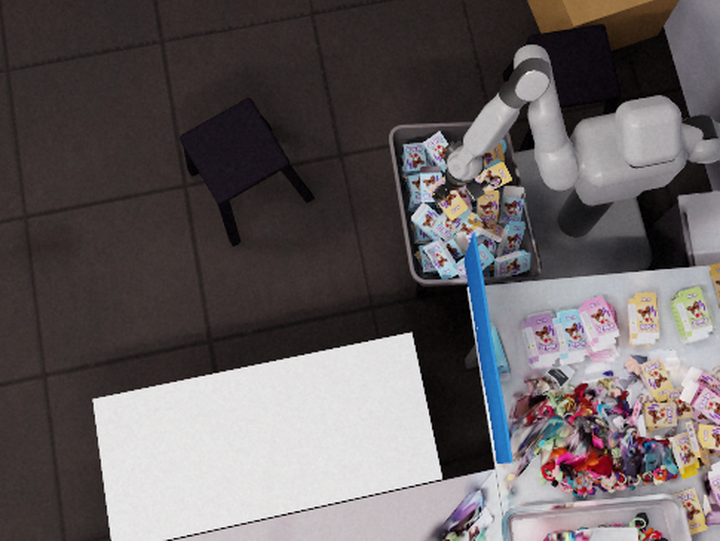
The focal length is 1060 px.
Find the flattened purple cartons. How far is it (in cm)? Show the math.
Location: (541, 330)
Opposite edges: (536, 315), (548, 365)
Span in the image = sqrt((548 - 536)**2 + (365 - 315)**2) = 51 px
Actual span ~ 15.1 cm
Distance from the camera = focal length * actual span / span in the image = 1060 * 15.1 / 51 = 313.8 cm
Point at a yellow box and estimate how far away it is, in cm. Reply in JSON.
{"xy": [662, 412], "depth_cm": 306.5}
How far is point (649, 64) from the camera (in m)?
4.18
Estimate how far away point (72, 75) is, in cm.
411.2
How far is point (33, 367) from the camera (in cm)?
381.8
